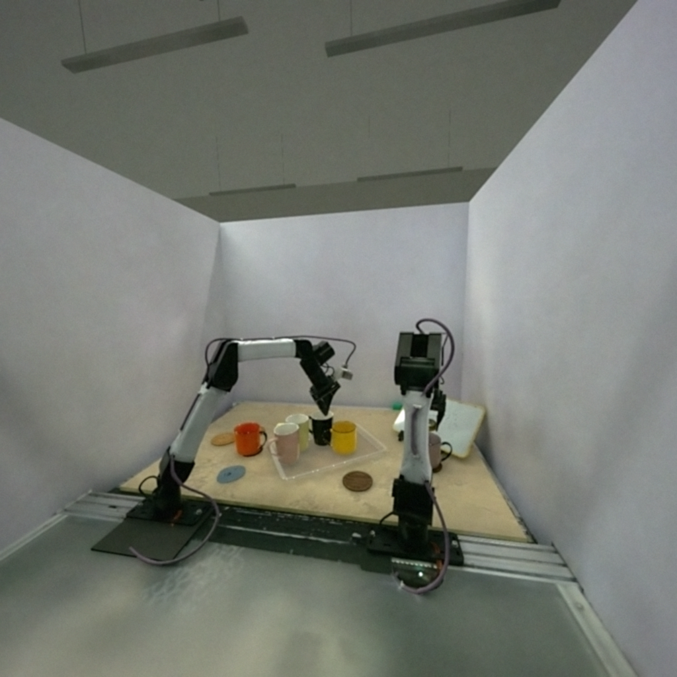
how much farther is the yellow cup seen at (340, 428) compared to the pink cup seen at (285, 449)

14.4 cm.

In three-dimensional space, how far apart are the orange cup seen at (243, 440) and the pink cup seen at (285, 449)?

17.4 cm.

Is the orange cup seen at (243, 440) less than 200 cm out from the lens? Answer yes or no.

Yes.

